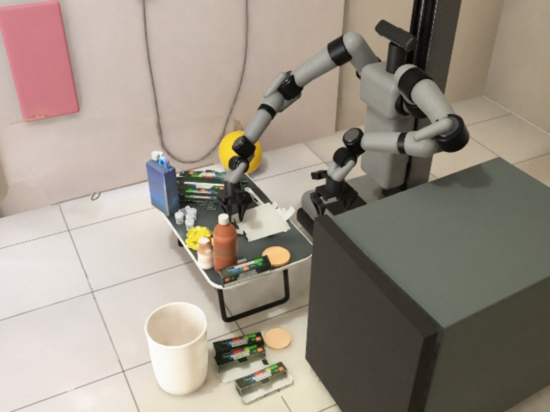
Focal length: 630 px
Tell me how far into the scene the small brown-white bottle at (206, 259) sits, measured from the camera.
~6.5 feet.
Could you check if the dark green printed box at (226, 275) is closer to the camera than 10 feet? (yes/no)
Yes.
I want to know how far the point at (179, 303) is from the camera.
~6.3 feet.
